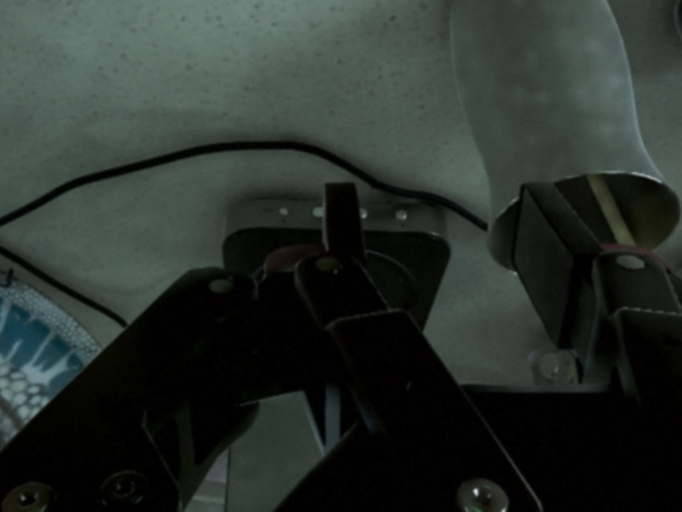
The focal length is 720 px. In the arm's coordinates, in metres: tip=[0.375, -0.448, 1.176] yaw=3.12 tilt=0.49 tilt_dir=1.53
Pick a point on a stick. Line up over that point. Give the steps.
Stick: at (622, 239)
Going straight down, the gripper lands: above the picture
Offset right in the picture: about 0.114 m
Offset up in the picture: about -0.133 m
Picture right, in the arm's axes = (cos(yaw), sin(yaw)) = (cos(3.12), sin(3.12)) = (-1.000, 0.022)
Picture up, in the arm's axes = (-sin(yaw), cos(yaw)) = (-0.022, -1.000)
Move = offset right * picture right + offset up * picture up = 0.114 * (-1.000, 0.022) + (-0.133) * (-0.022, -1.000) = (-0.111, 0.136) m
Target = tip + move = (0.375, -0.448) + (-0.111, 0.136) = (0.264, -0.312) m
Length of the move = sqrt((-0.111)^2 + 0.136^2) = 0.176 m
Lined up already (within 0.02 m)? 0.176 >= 0.02, so no
